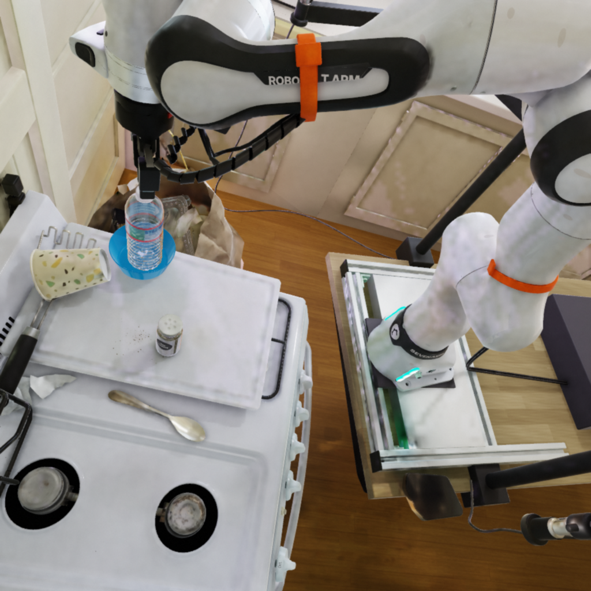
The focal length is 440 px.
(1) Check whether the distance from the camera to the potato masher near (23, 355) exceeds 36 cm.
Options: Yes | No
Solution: Yes
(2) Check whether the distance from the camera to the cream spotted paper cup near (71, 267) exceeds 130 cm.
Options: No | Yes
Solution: No
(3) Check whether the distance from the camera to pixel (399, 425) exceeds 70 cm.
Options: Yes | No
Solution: Yes
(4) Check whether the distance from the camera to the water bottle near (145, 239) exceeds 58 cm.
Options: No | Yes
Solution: Yes
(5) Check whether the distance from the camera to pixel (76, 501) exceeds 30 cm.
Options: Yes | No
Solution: Yes
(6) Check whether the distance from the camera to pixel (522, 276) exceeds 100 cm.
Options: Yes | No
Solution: No
